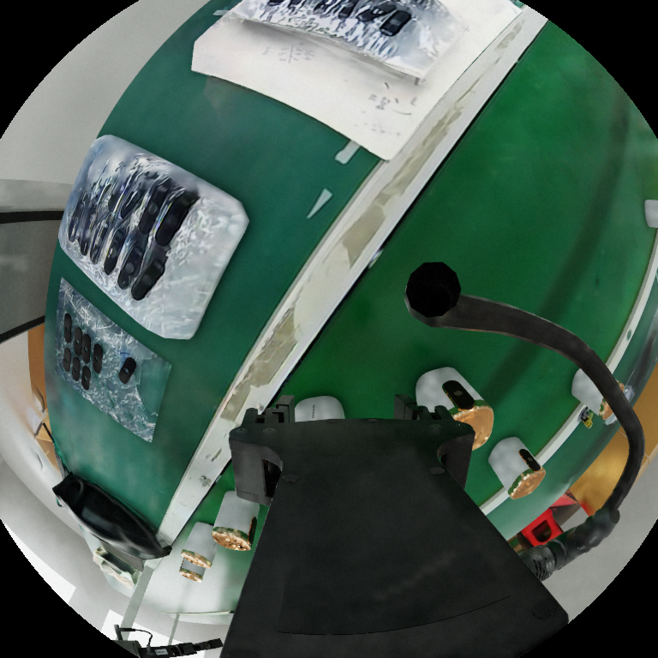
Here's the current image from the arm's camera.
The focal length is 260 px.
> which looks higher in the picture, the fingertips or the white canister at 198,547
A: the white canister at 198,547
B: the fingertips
B
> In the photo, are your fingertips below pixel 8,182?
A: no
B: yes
B
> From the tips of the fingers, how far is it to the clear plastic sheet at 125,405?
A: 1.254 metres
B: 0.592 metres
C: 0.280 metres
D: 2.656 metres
C
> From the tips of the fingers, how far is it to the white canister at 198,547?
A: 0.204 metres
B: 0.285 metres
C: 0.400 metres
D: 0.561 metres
C
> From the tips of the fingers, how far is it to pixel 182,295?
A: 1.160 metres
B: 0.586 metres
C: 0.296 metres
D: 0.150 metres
D
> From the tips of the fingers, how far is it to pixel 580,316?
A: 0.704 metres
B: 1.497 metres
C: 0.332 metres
C
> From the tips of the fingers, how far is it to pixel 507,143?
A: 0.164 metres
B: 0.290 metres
B
